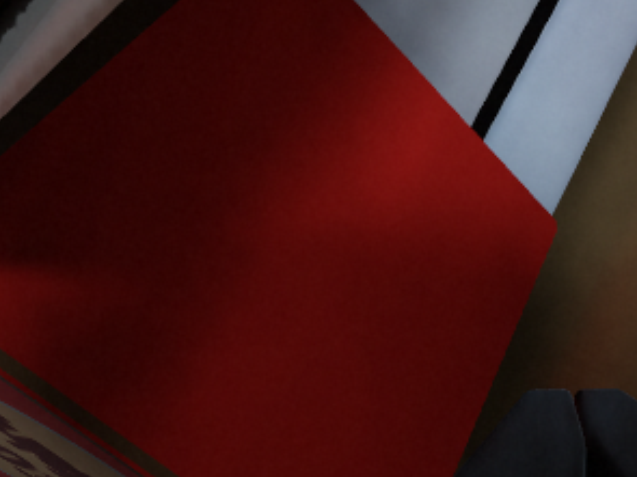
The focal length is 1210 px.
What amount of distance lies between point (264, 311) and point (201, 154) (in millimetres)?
21

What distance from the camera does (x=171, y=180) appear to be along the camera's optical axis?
0.467 feet

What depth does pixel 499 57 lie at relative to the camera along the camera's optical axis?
18.9 centimetres

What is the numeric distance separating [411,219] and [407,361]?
0.019 metres

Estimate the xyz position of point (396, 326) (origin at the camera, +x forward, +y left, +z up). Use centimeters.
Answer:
(16.1, -1.0, -1.2)

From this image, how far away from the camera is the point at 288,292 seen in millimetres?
151

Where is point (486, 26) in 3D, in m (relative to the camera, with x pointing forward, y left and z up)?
(0.187, -0.027, 0.033)

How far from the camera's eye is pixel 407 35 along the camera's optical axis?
177 millimetres

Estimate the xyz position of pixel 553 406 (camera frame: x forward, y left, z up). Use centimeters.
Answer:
(10.0, -2.0, -1.4)

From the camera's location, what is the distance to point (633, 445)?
0.089 m

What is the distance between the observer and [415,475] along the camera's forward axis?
0.162 metres

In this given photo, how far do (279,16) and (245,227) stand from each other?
0.090 ft

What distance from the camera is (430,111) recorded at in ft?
0.547

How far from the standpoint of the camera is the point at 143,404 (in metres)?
0.139

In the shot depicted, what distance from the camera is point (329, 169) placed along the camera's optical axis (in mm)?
156
